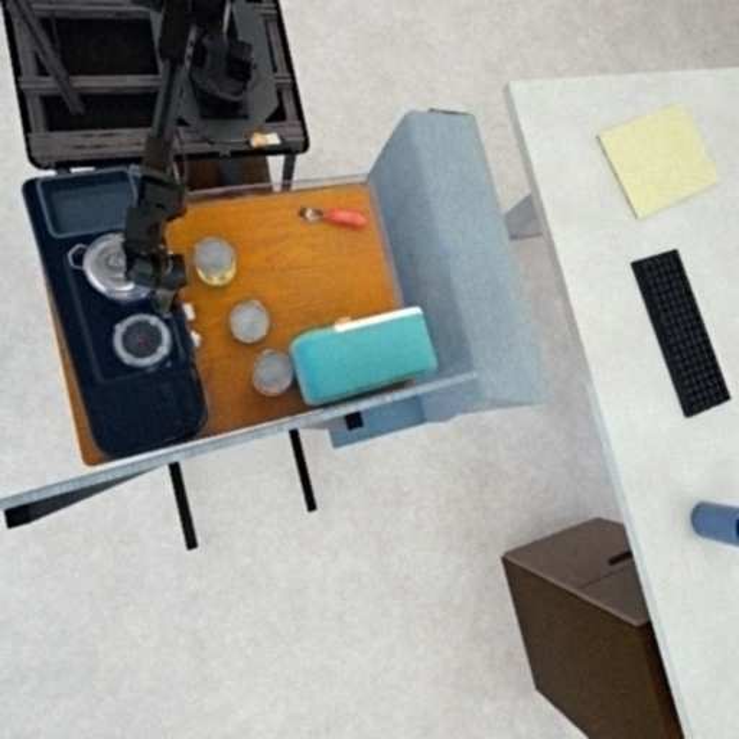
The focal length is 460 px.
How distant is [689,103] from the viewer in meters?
1.116

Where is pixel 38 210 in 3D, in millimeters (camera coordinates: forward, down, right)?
(718, -251, -521)

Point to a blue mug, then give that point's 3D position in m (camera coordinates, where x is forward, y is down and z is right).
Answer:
(702, 518), at (0.939, 0.307, 0.685)

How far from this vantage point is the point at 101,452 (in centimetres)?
70.2

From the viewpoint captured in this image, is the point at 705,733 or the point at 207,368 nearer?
the point at 207,368

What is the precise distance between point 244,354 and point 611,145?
93.1 cm

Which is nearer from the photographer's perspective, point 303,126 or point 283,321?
point 283,321

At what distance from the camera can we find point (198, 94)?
0.787m

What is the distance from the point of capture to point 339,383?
0.688 meters

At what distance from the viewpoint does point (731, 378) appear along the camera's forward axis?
3.419ft

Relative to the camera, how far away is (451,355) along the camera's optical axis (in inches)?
36.14

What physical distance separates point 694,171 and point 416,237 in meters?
0.718

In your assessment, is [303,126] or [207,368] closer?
[207,368]

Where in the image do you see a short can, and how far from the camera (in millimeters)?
(256,322), 799 millimeters

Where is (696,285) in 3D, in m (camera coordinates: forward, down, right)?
(1.051, -0.194, 0.753)

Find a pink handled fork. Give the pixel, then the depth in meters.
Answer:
[315,217], 0.870 meters

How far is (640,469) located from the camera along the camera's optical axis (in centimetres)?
95.1

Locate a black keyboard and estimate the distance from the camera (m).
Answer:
(677,315), 1.011 m

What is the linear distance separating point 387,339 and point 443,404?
32.7 cm

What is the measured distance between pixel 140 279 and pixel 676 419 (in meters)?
1.062

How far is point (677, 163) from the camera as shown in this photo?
3.519 feet
